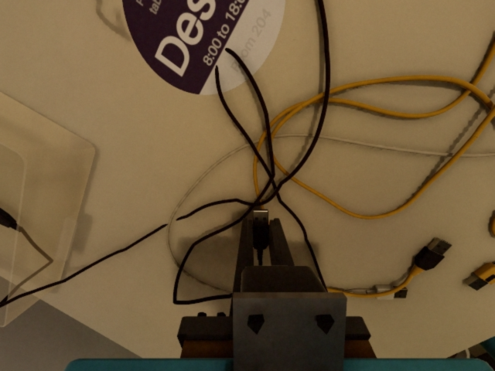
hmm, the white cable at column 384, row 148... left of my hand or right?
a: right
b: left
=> a
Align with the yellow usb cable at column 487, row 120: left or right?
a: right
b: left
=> a
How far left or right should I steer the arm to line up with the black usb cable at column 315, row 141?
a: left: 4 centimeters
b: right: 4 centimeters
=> b
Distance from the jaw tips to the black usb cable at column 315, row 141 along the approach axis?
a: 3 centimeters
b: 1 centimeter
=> a
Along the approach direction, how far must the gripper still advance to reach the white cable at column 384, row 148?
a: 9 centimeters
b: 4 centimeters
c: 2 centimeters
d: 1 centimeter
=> b
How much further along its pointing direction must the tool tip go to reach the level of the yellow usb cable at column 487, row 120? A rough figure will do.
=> 3 centimeters
